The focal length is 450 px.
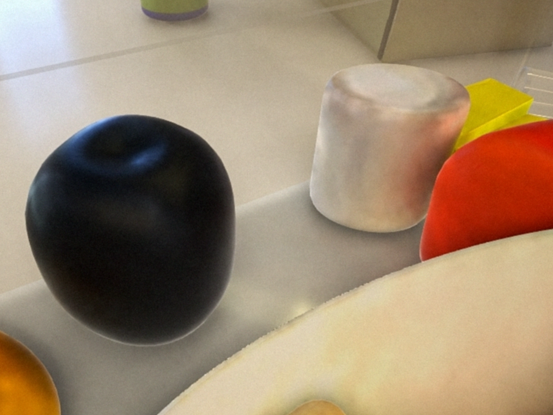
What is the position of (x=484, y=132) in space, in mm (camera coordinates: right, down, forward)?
(83, -30, 192)

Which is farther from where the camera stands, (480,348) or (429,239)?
(429,239)

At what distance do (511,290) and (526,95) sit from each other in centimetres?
14.0

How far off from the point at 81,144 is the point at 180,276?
0.040m

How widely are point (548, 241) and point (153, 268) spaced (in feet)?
0.281

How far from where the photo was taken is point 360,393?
0.294ft

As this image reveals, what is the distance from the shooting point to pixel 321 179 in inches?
6.53

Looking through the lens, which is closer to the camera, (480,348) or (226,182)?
(480,348)

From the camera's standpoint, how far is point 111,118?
0.118 m

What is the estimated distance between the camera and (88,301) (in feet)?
0.336

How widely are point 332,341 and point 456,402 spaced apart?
1.01 inches

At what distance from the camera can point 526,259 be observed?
0.101m

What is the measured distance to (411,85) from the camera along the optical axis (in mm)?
151

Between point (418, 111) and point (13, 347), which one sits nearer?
point (13, 347)

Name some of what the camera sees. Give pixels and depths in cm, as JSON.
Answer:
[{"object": "whitish cylinder", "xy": [403, 114], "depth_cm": 13.9}, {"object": "black round toy", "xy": [90, 218], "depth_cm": 9.3}]

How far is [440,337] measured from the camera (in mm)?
94

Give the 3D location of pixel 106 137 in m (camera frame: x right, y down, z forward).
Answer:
(-0.042, -0.017, 0.110)

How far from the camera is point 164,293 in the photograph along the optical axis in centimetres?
10.1
